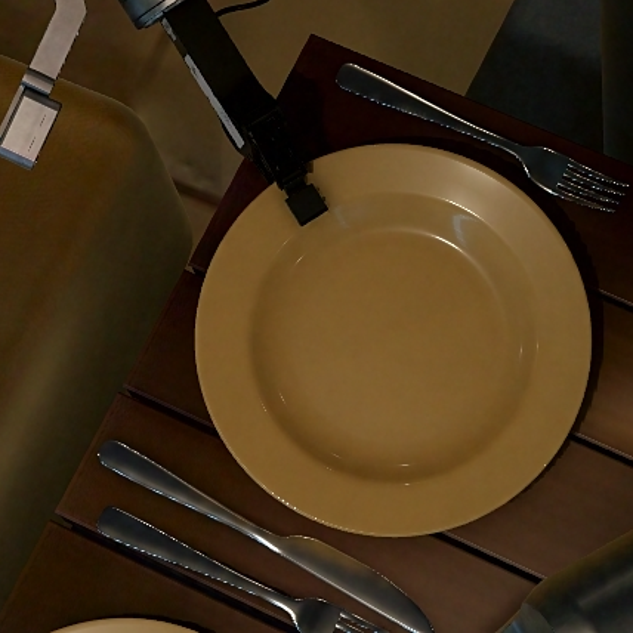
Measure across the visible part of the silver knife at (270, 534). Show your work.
Physical size ≈ 21.7 cm
Edges: (102, 444), (427, 618)
Apparent size = √((427 - 102)² + (618 - 444)²) = 369 px
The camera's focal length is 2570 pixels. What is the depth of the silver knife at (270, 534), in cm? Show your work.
Depth = focal length × physical size / apparent size = 2570 × 21.7 / 369 = 151.1 cm
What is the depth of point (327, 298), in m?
1.489
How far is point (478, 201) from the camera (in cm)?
148.3
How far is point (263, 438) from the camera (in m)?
1.459
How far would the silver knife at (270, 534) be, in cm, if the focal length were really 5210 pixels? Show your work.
Depth = focal length × physical size / apparent size = 5210 × 21.7 / 369 = 306.4 cm
